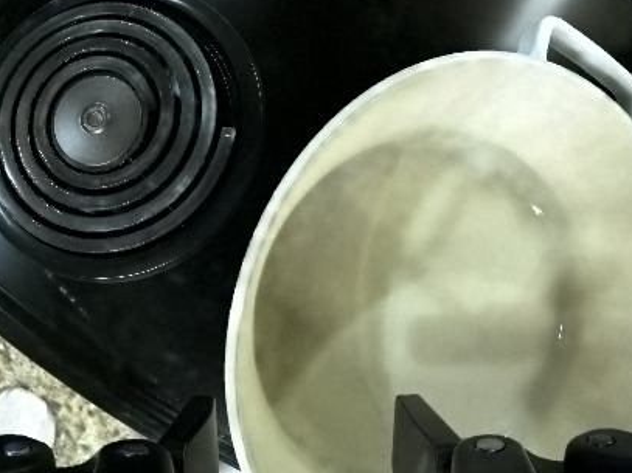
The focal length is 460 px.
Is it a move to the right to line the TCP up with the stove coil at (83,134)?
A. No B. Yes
A

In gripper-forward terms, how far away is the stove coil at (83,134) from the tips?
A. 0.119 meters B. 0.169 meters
A

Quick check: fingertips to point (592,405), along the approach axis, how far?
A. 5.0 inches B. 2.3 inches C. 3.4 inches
A

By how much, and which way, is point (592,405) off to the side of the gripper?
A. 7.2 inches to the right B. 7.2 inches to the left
A

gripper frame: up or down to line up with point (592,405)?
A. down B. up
A

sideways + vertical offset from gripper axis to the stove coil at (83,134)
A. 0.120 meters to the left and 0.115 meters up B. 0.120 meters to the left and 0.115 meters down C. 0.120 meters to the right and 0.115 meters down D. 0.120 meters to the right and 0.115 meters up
A

